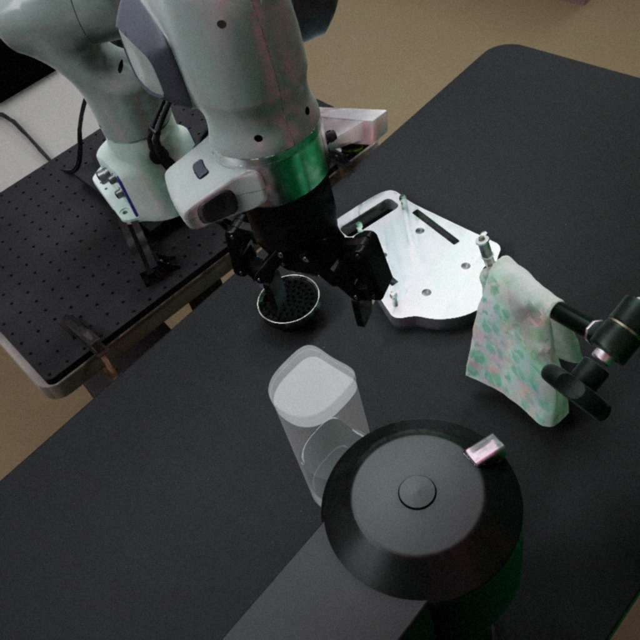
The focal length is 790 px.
Q: Estimate how far the round black container at (292, 326) lies from the towel at (502, 321) in the physical scene. Use centimeters. Leave out the unit.
A: 31.0
Q: Say the depth of the spot at pixel (250, 636). Use centimeters. Leave out the unit.
A: 54.5
Q: At what distance from the camera does the round black container at (292, 326) appear in centimeters? Leave out the unit.
A: 107.2
Q: What's the distance from my viewpoint to the perforated black disc at (314, 291) in centimeters? Leave out the unit.
A: 109.7
Q: Which is closest to the camera between the spot at pixel (253, 69) and the spot at pixel (450, 160)?
A: spot at pixel (253, 69)
Q: Looking at this photo, what's the depth of the towel at (502, 321) in centimeters? Leave out the unit.
A: 87.8
Q: How far is it from the spot at pixel (250, 636) over to the perforated black disc at (314, 291) in centimeters? Leave out the unit.
A: 61.1
